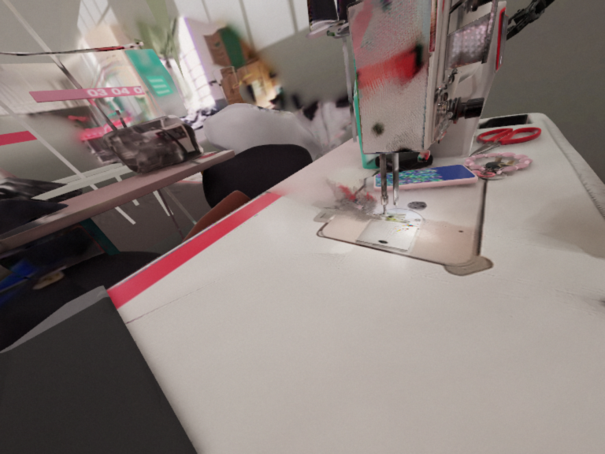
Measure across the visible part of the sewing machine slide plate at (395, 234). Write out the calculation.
Actual size: about 6.3 cm
Opposite edges: (363, 228), (413, 237)
Apparent size = sqrt((413 - 363)^2 + (237 - 228)^2) = 51 px
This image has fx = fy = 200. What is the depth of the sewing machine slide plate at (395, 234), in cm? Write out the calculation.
Distance = focal length * actual size / apparent size = 200 * 6.3 / 51 = 24.7 cm
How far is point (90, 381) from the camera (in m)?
0.172
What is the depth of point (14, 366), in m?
0.201
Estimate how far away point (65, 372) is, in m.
0.184
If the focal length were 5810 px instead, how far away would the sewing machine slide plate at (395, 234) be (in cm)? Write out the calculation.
Distance = focal length * actual size / apparent size = 5810 * 6.3 / 51 = 717.7 cm
